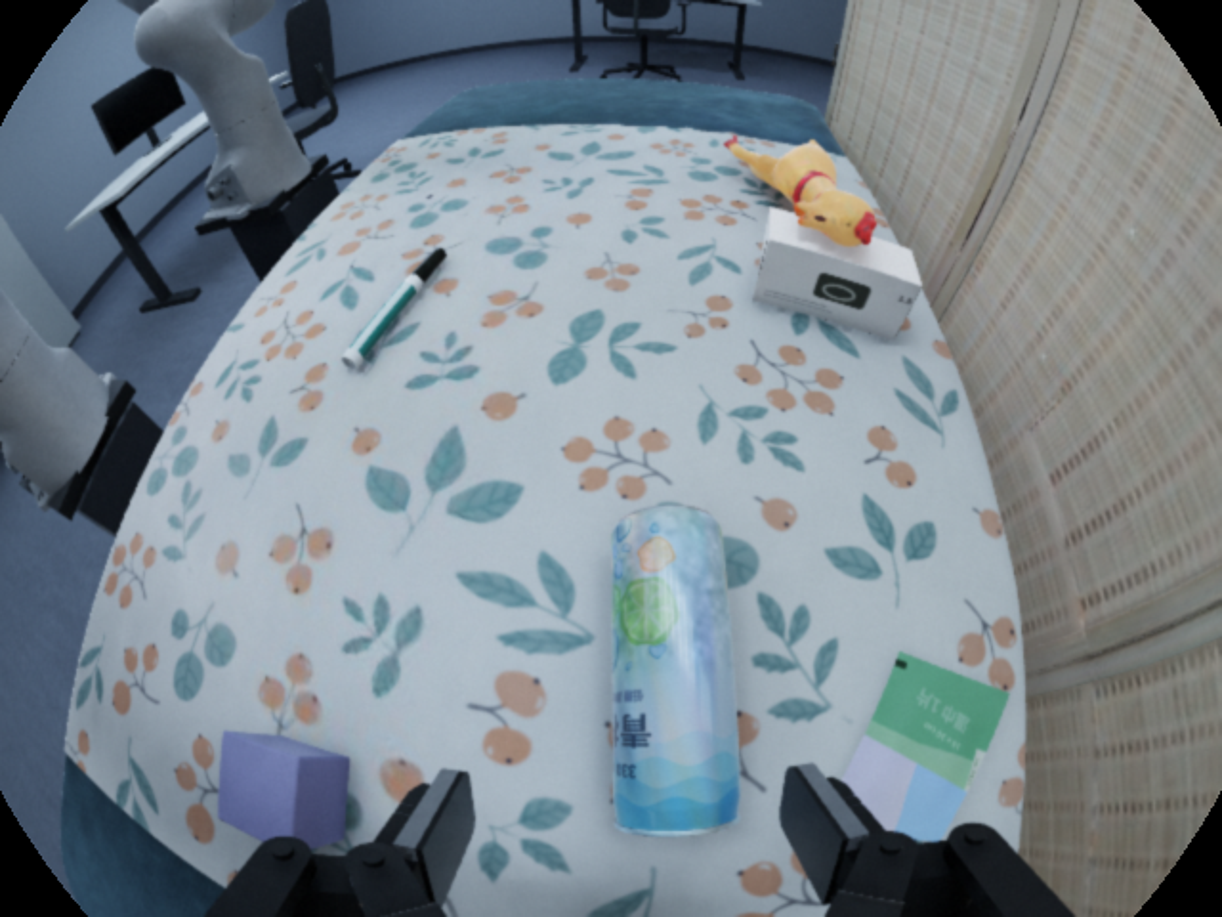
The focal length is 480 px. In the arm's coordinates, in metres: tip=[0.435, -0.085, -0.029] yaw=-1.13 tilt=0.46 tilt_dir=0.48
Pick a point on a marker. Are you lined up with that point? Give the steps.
Marker: pixel (367, 339)
Where the gripper would land: (625, 770)
Error right in the picture ≈ -0.201 m
Error up in the picture ≈ 0.279 m
Picture right, in the arm's axes = (cos(yaw), sin(yaw)) = (cos(-1.13), sin(-1.13)) = (0.427, -0.904)
Picture up, in the arm's axes = (-sin(yaw), cos(yaw)) = (0.904, 0.427)
Move = error right * picture right + error up * picture up = -0.201 * (0.427, -0.904) + 0.279 * (0.904, 0.427) = (0.166, 0.301) m
Goal = tip + move = (0.435, -0.085) + (0.166, 0.301) = (0.601, 0.216) m
Distance to move = sqrt(0.166^2 + 0.301^2) = 0.344 m
Lined up (within 0.02 m)? 0.344 >= 0.02, so no
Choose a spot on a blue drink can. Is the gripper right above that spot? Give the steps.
Blue drink can: pixel (688, 702)
Where the gripper would land: (625, 770)
Error right in the picture ≈ 0.025 m
Error up in the picture ≈ 0.029 m
Picture right, in the arm's axes = (cos(yaw), sin(yaw)) = (cos(-1.13), sin(-1.13)) = (0.427, -0.904)
Picture up, in the arm's axes = (-sin(yaw), cos(yaw)) = (0.904, 0.427)
Move = error right * picture right + error up * picture up = 0.025 * (0.427, -0.904) + 0.029 * (0.904, 0.427) = (0.037, -0.010) m
Goal = tip + move = (0.435, -0.085) + (0.037, -0.010) = (0.472, -0.095) m
Distance to move = sqrt(0.037^2 + (-0.010)^2) = 0.038 m
Lined up (within 0.02 m)? 0.038 >= 0.02, so no
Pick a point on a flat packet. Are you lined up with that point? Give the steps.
Flat packet: pixel (913, 757)
Where the gripper would land: (625, 770)
Error right in the picture ≈ 0.158 m
Error up in the picture ≈ -0.019 m (measured parallel to the ground, though from here the point appears above the landing spot)
Picture right, in the arm's axes = (cos(yaw), sin(yaw)) = (cos(-1.13), sin(-1.13)) = (0.427, -0.904)
Picture up, in the arm's axes = (-sin(yaw), cos(yaw)) = (0.904, 0.427)
Move = error right * picture right + error up * picture up = 0.158 * (0.427, -0.904) + (-0.019) * (0.904, 0.427) = (0.050, -0.151) m
Goal = tip + move = (0.435, -0.085) + (0.050, -0.151) = (0.485, -0.236) m
Distance to move = sqrt(0.050^2 + (-0.151)^2) = 0.159 m
Lined up (within 0.02 m)? 0.159 >= 0.02, so no
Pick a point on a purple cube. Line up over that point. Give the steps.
Purple cube: pixel (298, 778)
Where the gripper would land: (625, 770)
Error right in the picture ≈ -0.149 m
Error up in the picture ≈ -0.025 m
Picture right, in the arm's axes = (cos(yaw), sin(yaw)) = (cos(-1.13), sin(-1.13)) = (0.427, -0.904)
Picture up, in the arm's axes = (-sin(yaw), cos(yaw)) = (0.904, 0.427)
Move = error right * picture right + error up * picture up = -0.149 * (0.427, -0.904) + (-0.025) * (0.904, 0.427) = (-0.086, 0.124) m
Goal = tip + move = (0.435, -0.085) + (-0.086, 0.124) = (0.349, 0.039) m
Distance to move = sqrt((-0.086)^2 + 0.124^2) = 0.151 m
Lined up to begin with (within 0.02 m)? 0.151 >= 0.02, so no
